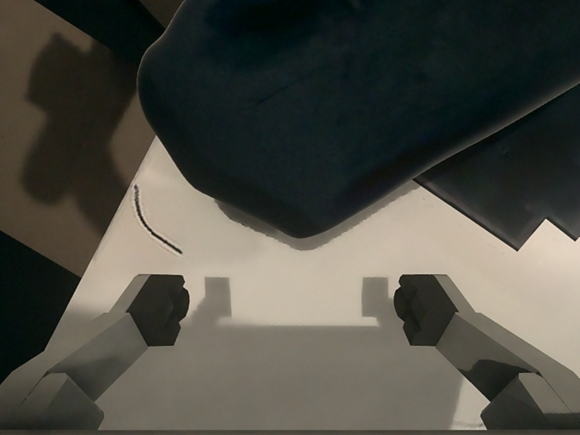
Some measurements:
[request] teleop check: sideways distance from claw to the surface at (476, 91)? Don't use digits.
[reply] right by six centimetres
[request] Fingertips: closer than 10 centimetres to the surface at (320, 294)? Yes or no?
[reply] yes
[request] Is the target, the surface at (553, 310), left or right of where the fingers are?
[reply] right
